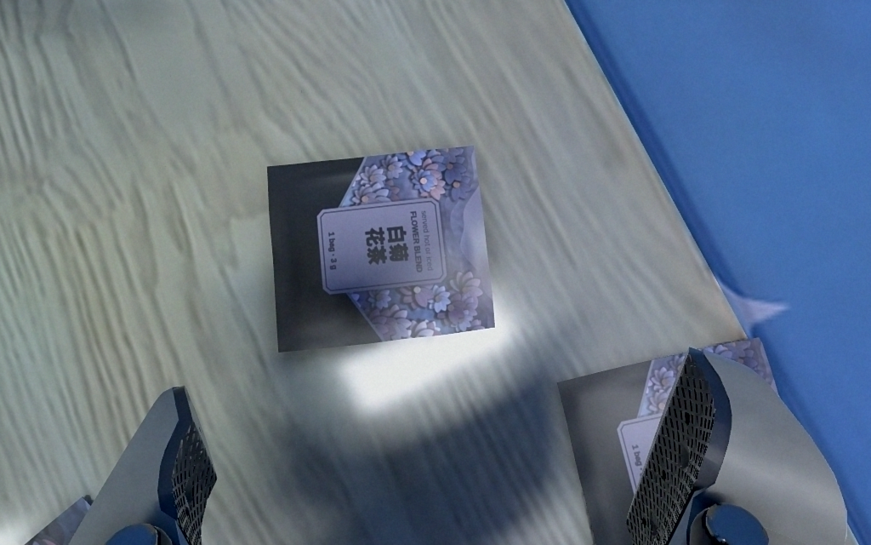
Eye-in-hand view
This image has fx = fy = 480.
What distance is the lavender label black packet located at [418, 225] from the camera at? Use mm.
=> Roughly 200 mm
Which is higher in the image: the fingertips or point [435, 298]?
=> Point [435, 298]
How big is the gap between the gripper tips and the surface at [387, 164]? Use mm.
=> Roughly 105 mm
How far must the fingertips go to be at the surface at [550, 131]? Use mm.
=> Roughly 132 mm
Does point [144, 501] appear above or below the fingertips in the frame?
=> Below
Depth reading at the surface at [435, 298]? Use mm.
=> Roughly 198 mm
